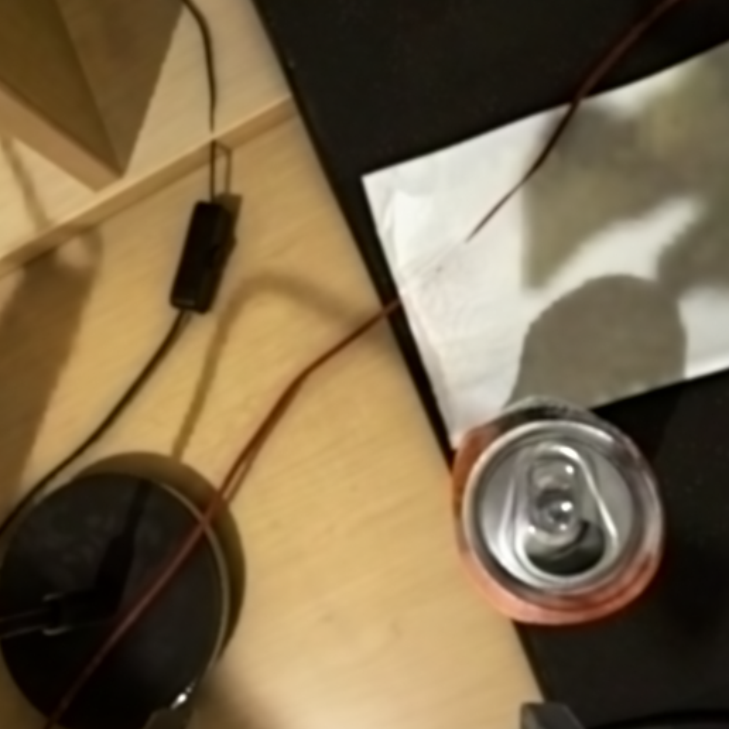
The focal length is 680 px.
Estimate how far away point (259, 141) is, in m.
0.38
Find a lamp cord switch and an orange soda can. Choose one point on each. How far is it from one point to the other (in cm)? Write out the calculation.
Lamp cord switch: pixel (192, 300), depth ≈ 34.6 cm
Orange soda can: pixel (560, 534), depth ≈ 19.6 cm
Difference in the image plane ≈ 15.7 cm
Depth difference = 34.6 - 19.6 = 15.0 cm
Distance = √(difference in the image plane² + depth difference²) = √(15.7² + 15.0²) = 21.7 cm
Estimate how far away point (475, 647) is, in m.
0.31
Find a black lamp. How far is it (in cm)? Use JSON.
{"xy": [122, 522], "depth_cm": 33.4}
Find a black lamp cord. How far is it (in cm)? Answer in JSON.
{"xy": [130, 392], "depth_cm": 35.8}
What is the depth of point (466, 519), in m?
0.20
